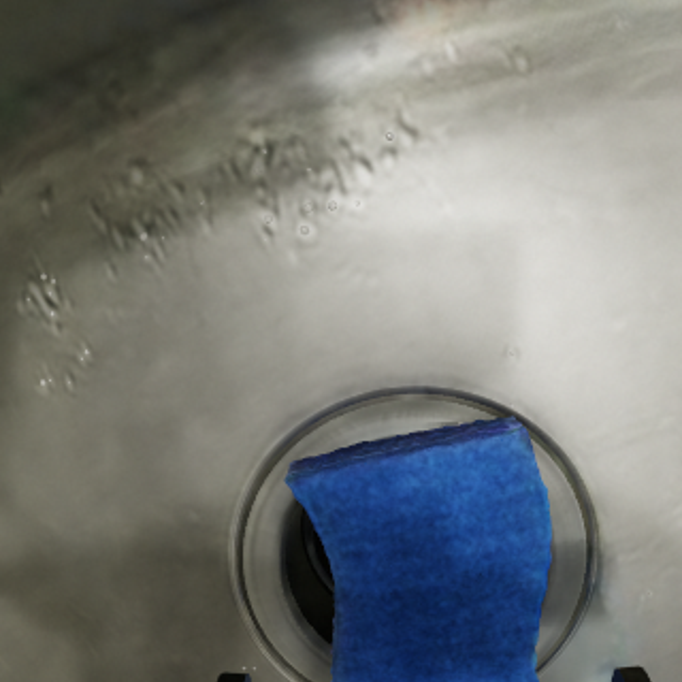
### What's the camera depth reading for the blue sponge cloth at (461, 636)?
About 161 mm

### Need depth of the surface at (668, 261) from the camera.
About 165 mm

### is the camera less than 70 mm away from the surface at (356, 18)
Yes or no?
No

### What's the straight distance from the blue sponge cloth at (461, 636) over to the surface at (295, 222)?
About 130 mm

### For this image, determine the depth of the surface at (295, 222).
About 173 mm

### Distance of the surface at (516, 536) from the lens?
About 158 mm

### I'm trying to figure out if the surface at (173, 589) or the surface at (655, 139) is closer to the camera. Which?
The surface at (655, 139)

### How far away from the viewer does the surface at (295, 41) sit?
About 160 mm

